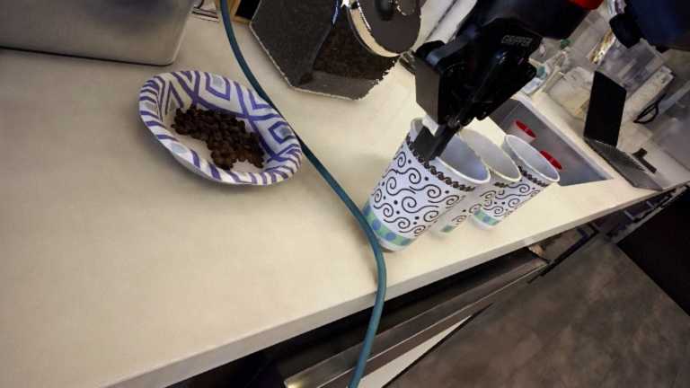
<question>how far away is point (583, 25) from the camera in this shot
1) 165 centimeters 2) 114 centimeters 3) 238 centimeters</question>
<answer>1</answer>
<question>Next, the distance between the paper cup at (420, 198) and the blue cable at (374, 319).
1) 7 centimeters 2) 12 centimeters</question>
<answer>2</answer>
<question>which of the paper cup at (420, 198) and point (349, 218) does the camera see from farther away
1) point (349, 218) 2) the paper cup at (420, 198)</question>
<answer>1</answer>
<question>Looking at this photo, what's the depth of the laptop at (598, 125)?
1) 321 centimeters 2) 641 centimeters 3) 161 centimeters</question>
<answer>3</answer>
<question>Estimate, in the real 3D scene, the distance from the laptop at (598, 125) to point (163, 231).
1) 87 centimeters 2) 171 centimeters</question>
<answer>2</answer>
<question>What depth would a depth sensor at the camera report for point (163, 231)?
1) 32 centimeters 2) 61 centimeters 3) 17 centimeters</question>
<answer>1</answer>
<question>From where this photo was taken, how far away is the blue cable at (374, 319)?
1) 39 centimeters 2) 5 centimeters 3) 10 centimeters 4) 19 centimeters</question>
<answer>1</answer>
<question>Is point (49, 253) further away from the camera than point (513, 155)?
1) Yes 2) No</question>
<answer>2</answer>
